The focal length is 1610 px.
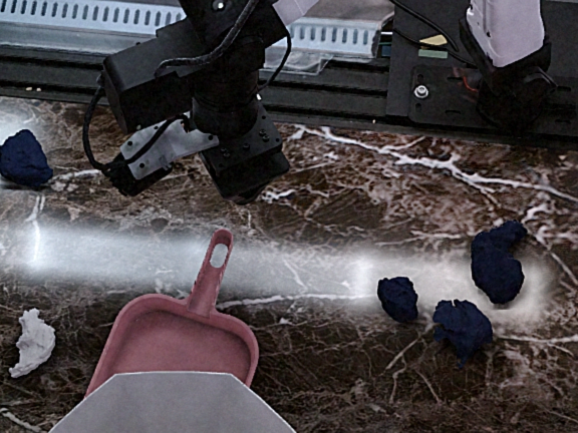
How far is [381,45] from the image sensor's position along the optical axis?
169.2 cm

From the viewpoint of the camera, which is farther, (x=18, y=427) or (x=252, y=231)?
(x=252, y=231)

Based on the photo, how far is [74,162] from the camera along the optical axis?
1615 millimetres

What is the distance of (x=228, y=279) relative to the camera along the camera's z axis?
155.8cm

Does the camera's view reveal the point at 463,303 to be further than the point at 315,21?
No

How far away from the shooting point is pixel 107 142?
162.7 centimetres

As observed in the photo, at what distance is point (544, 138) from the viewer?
64.84 inches

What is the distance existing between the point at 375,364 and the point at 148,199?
0.924ft

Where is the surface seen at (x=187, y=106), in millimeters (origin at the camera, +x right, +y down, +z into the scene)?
(-83, -90, 1315)

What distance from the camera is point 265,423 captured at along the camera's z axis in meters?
1.214

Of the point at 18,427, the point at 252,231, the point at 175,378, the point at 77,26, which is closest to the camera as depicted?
the point at 175,378

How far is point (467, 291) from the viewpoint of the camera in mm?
1556

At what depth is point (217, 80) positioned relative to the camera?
1.312 metres

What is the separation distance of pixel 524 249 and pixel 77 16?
525 millimetres

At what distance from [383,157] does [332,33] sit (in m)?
0.155

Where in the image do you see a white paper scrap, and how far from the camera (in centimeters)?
[34, 328], 150.7 centimeters

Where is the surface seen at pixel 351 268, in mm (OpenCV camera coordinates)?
(61, 50, 1566)

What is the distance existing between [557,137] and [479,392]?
0.289 meters
